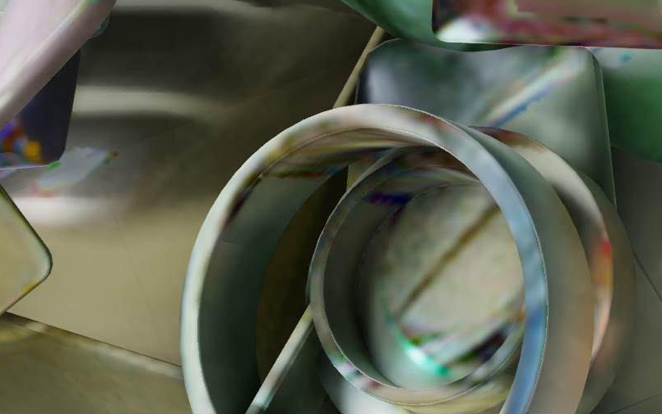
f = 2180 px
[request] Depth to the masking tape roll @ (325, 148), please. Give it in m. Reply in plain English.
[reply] Looks like 0.411 metres.
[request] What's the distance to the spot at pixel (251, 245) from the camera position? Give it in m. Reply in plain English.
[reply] I'd estimate 0.422 metres.
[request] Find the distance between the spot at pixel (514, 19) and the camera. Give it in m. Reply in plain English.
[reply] Roughly 0.431 metres.
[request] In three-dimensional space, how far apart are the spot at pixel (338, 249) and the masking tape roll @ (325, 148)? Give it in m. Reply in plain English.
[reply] Estimated: 0.024 metres.
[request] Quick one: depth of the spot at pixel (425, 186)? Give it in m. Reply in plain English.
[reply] Depth: 0.427 metres.
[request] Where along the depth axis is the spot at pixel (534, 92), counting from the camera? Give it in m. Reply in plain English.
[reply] Roughly 0.452 metres.
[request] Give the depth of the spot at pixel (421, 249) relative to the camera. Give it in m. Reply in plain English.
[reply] Looks like 0.427 metres.
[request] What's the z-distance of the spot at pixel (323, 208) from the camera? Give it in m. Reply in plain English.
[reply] Maybe 0.482 metres.
